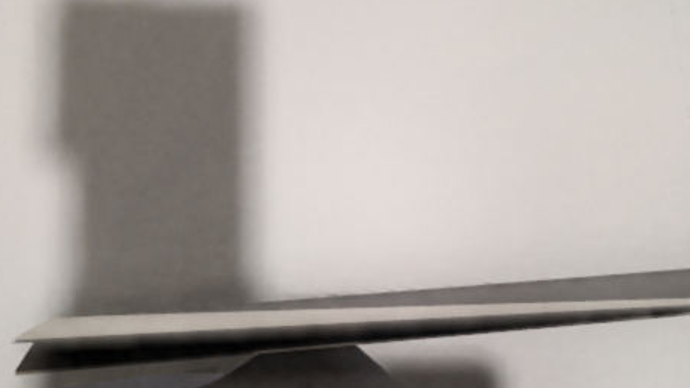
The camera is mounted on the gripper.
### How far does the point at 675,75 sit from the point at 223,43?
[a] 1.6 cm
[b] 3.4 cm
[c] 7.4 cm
c

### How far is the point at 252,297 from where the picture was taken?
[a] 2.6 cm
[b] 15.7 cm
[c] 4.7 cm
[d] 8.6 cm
b

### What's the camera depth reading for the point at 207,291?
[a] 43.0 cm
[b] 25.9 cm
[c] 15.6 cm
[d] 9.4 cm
c

